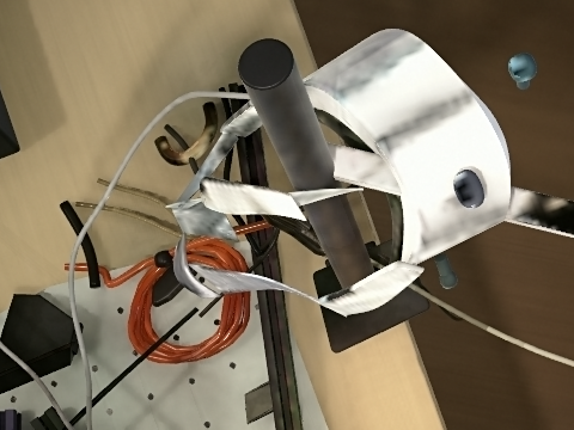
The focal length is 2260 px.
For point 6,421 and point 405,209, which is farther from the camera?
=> In this photo, of point 6,421 and point 405,209, the more distant one is point 6,421.
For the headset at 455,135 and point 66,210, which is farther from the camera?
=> In this photo, of the headset at 455,135 and point 66,210, the more distant one is point 66,210.
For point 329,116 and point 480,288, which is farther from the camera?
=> In this photo, of point 329,116 and point 480,288, the more distant one is point 480,288.
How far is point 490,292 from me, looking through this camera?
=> Point 490,292 has a depth from the camera of 2.83 m.
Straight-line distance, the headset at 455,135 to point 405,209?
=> The headset at 455,135 and point 405,209 sit about 0.06 m from each other.
